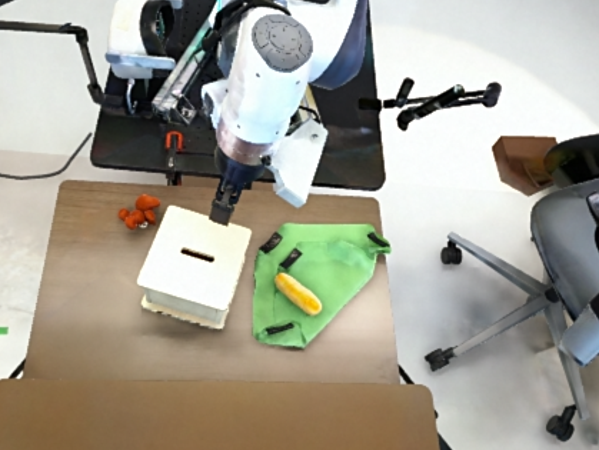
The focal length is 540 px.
- Please tell me the depth of the wooden toy coin box at (x=190, y=277) as seen from the camera. Use centimeters.
= 85.1
- Which one's nearer, the bread roll toy at (x=305, y=296) or point (x=588, y=376)?
= bread roll toy at (x=305, y=296)
- i need the depth for the green cloth at (x=335, y=253)
Use centimeters.
= 103.1
- Where along the depth axis is point (x=401, y=293), counting from the camera? Use centimeters.
= 182.5
- what depth is point (x=591, y=389) at
Use centimeters.
= 178.6
- At what distance from the camera does point (x=113, y=112) appear? Use centimeters.
= 109.1
- How far is point (x=365, y=362) from me, looking through this camera? Use centimeters.
= 95.5
- How far are the bread roll toy at (x=305, y=296) and the green cloth at (x=335, y=253) from each other? Use centimeters.
= 11.7
